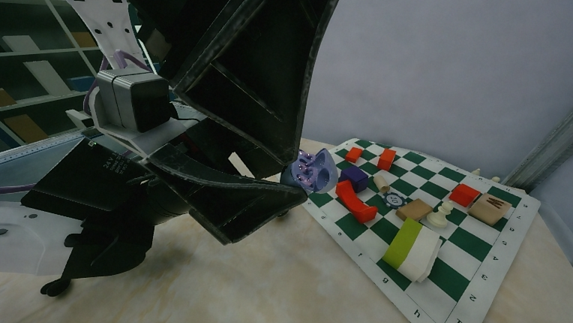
If I drew a straight line from the green box seen at (x=399, y=252) to the purple toy brick seen at (x=348, y=174), how long would it be?
~148 mm
How far does the camera sit from the red block seen at (x=460, y=192)?
~287 mm
Please determine how far apart the red block seen at (x=460, y=192) and the tan wooden block seen at (x=420, y=209) are.
~83 mm
how far apart the white block seen at (x=424, y=260) and the spot at pixel (x=16, y=158)
~1069 mm
